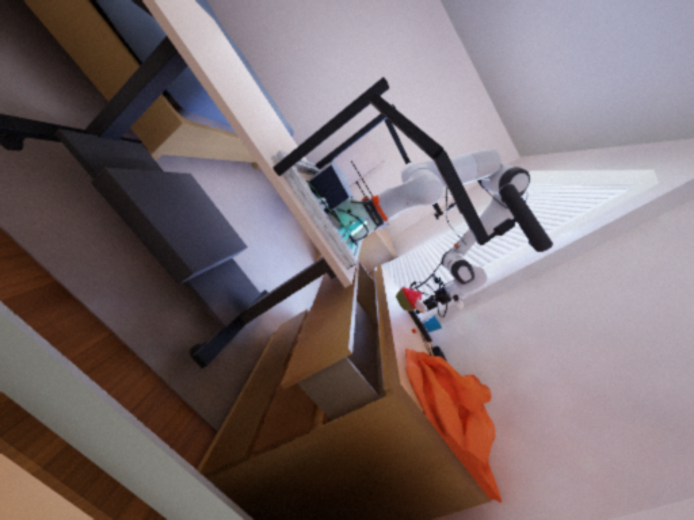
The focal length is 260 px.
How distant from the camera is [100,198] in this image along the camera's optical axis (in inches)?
42.52

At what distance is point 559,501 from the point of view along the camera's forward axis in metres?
0.661

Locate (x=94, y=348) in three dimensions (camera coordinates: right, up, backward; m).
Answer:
(-0.788, -0.277, -0.799)

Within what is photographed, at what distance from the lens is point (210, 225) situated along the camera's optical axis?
1.227 metres

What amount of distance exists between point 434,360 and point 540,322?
69.6cm

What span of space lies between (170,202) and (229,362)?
0.750 metres

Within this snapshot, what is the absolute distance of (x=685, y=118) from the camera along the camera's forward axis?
1.386 metres

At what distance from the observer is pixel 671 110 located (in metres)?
1.420

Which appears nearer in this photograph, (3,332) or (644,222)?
(3,332)

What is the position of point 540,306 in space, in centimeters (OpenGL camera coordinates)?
(90.0, -21.8, -119.4)

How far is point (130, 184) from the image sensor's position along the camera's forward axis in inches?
37.67

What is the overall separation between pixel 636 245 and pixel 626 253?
2.41 inches

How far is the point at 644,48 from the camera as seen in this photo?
1369mm

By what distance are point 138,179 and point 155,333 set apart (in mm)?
604

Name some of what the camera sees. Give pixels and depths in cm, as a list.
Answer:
- orange blanket (433,378): 70.7 cm

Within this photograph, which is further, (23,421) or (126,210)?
(126,210)

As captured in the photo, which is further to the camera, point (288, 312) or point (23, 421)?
point (288, 312)

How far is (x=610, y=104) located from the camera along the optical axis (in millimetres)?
1705
